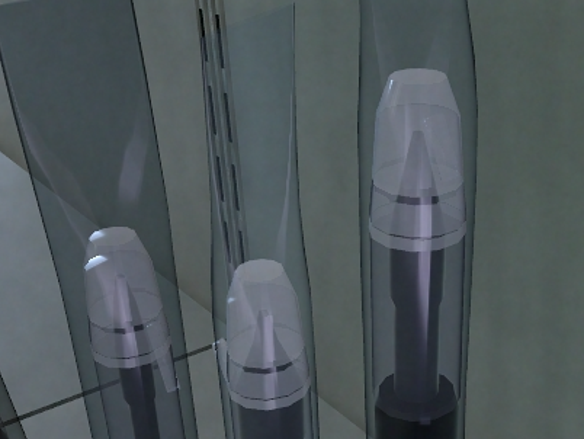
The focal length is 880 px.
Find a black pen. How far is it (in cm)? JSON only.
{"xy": [414, 76], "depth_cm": 7.0}
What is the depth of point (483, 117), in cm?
19.9
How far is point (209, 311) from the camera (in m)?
0.355
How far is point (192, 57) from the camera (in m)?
0.295
